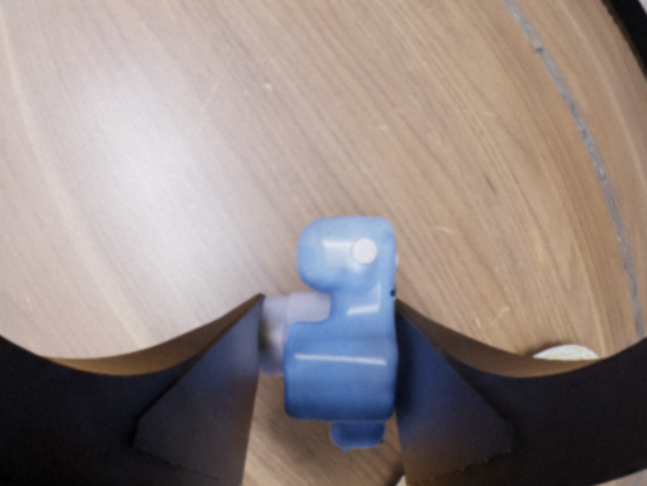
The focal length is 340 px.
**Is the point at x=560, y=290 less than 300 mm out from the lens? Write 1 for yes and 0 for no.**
1

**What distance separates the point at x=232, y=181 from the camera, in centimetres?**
16.1 cm.

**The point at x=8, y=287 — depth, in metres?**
0.132 m.

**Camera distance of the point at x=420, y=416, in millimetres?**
77 mm.

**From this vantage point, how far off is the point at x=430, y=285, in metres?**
0.186 m.

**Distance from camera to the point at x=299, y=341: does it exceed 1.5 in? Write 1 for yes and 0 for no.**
1

